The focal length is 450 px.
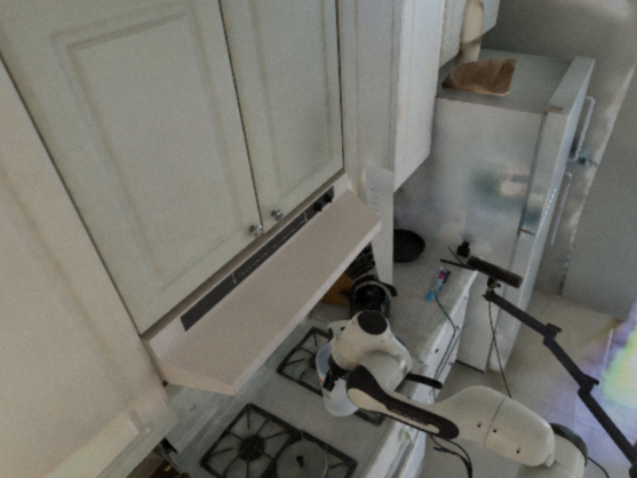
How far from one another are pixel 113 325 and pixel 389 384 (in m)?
0.560

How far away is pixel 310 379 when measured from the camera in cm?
171.9

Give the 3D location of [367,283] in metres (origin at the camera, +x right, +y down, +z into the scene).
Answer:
(0.229, 0.204, 2.059)

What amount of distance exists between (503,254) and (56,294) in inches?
74.53

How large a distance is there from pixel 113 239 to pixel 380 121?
38.93 inches

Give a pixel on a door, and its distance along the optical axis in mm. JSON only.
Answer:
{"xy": [288, 44], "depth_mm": 1011}

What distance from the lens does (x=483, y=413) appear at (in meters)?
0.858

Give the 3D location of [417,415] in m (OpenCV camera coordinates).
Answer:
(0.202, 0.357, 0.889)

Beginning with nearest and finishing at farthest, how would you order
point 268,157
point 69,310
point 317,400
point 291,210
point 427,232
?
1. point 69,310
2. point 268,157
3. point 291,210
4. point 317,400
5. point 427,232

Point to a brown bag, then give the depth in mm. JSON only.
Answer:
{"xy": [471, 79], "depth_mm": 1804}

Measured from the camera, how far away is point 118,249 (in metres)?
0.800

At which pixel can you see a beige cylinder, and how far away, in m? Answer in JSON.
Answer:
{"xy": [471, 52], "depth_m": 1.914}

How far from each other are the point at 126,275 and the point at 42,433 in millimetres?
296

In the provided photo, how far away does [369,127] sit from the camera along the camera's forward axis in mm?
1455

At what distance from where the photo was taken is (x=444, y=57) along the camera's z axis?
5.986 ft

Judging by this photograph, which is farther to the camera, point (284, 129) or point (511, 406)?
point (284, 129)

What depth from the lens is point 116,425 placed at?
3.015 ft

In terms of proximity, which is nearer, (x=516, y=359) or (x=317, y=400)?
(x=317, y=400)

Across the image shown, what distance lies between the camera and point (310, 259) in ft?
3.934

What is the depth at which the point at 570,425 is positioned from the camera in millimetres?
2375
